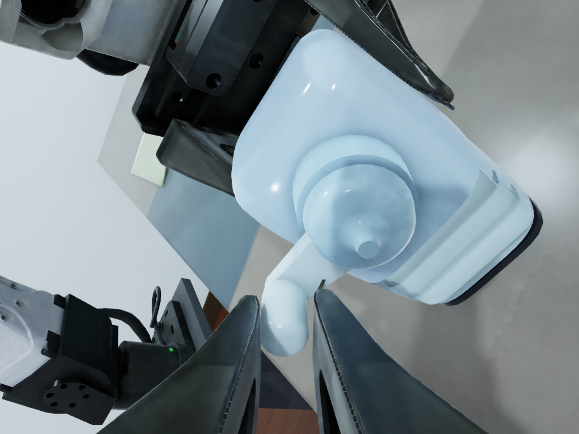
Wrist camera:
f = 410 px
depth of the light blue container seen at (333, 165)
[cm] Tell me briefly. Somewhere near 9 centimeters.
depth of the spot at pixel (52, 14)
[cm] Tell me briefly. Somewhere near 11 centimeters.
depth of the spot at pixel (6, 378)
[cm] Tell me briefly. Somewhere near 31 centimeters.
